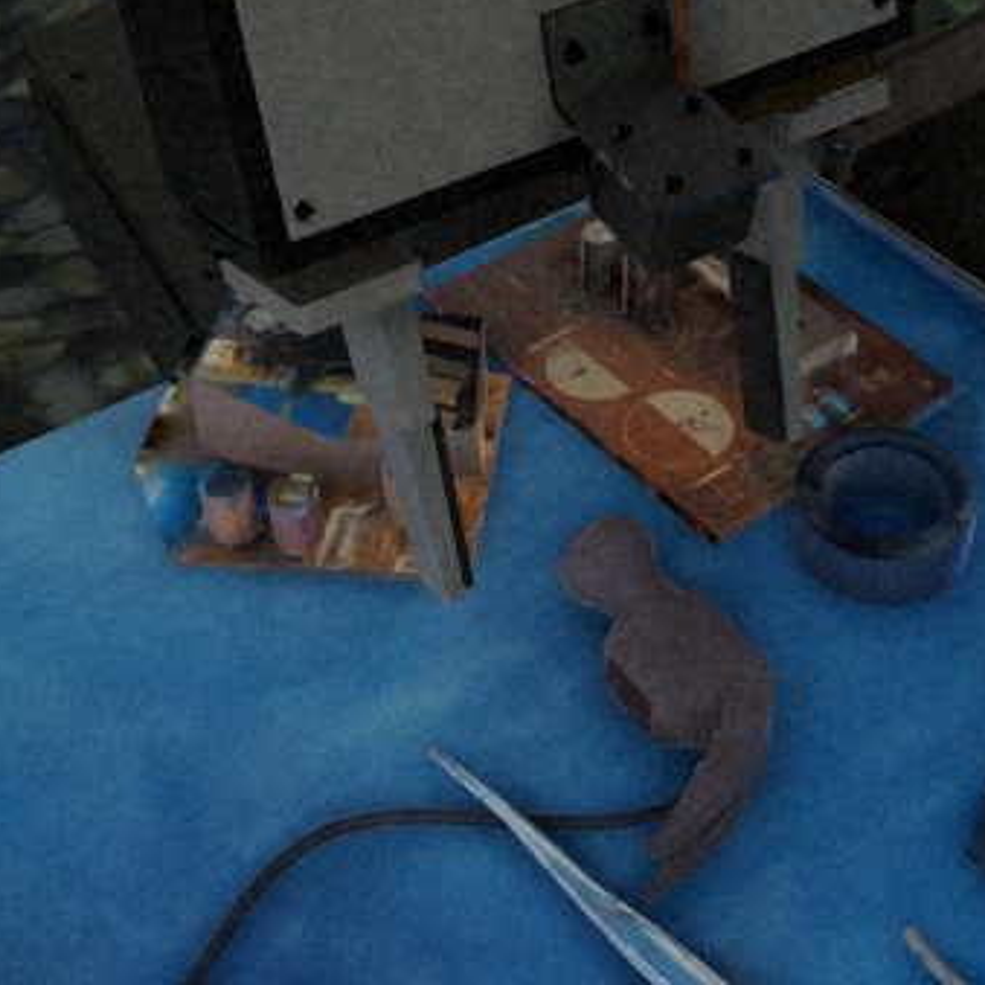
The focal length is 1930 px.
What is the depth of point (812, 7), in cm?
38.6
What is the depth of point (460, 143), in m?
0.354
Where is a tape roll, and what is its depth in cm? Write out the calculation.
Location: (887, 576)
Opposite edges: (793, 517), (975, 517)
Size in the image = 975 - 793 = 182 px
Physical size ≈ 4.9 cm
Depth = focal length × physical size / size in the image = 1930 × 4.9 / 182 = 52.0 cm
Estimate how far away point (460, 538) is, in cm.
40.8
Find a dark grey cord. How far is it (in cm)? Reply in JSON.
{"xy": [210, 951], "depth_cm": 45.4}
